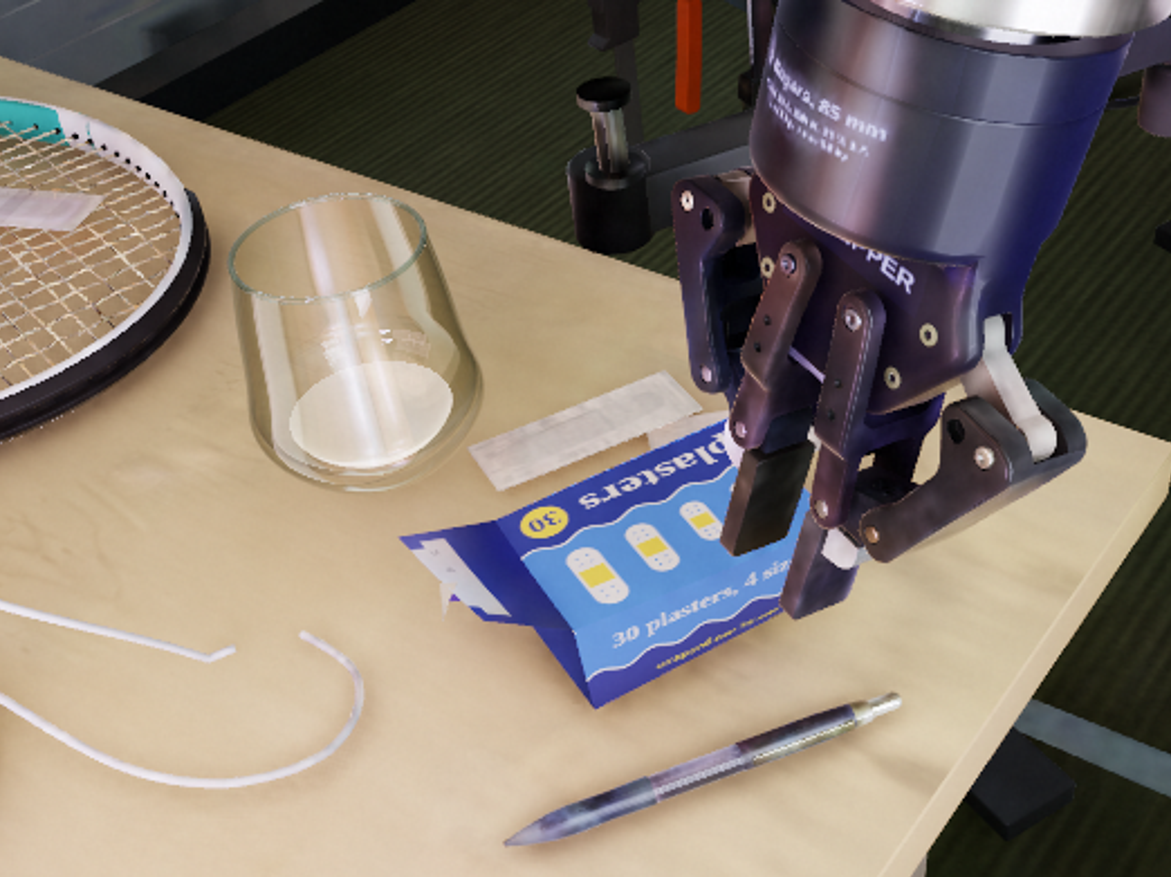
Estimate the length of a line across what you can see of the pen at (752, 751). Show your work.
Physical size ~ 14.1 cm
Edge pixels: (502, 845), (900, 697)
Apparent size = sqrt((900 - 502)**2 + (845 - 697)**2) = 425 px
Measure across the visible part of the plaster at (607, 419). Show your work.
Physical size ~ 9.5 cm
Edge pixels: (482, 469), (684, 389)
Apparent size = sqrt((684 - 482)**2 + (469 - 389)**2) = 217 px
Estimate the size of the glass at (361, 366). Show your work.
Physical size ~ 12.1 cm
Edge pixels: (337, 192), (380, 493)
Apparent size = sqrt((380 - 337)**2 + (493 - 192)**2) = 304 px
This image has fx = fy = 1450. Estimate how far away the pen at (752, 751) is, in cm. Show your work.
Depth = focal length * physical size / apparent size = 1450 * 14.1 / 425 = 48.1 cm
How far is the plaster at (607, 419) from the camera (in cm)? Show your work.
Depth = focal length * physical size / apparent size = 1450 * 9.5 / 217 = 63.5 cm
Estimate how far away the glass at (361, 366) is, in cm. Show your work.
Depth = focal length * physical size / apparent size = 1450 * 12.1 / 304 = 57.7 cm
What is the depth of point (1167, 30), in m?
0.501
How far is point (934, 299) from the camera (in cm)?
32.8
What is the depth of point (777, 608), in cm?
51.8
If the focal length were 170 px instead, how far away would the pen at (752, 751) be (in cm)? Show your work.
Depth = focal length * physical size / apparent size = 170 * 14.1 / 425 = 5.6 cm
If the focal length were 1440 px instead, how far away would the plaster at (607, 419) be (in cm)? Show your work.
Depth = focal length * physical size / apparent size = 1440 * 9.5 / 217 = 63.0 cm
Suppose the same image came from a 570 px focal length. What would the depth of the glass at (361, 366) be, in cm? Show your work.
Depth = focal length * physical size / apparent size = 570 * 12.1 / 304 = 22.7 cm
